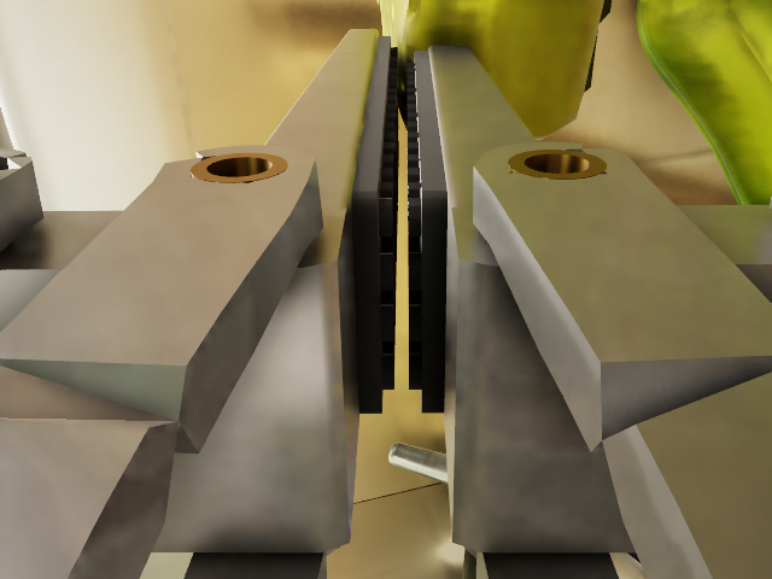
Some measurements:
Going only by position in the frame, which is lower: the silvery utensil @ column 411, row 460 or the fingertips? The silvery utensil @ column 411, row 460
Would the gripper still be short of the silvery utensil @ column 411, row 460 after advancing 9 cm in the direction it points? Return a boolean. False
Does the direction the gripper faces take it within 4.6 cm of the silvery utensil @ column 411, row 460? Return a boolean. False
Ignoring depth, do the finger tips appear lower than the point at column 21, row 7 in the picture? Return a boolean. True
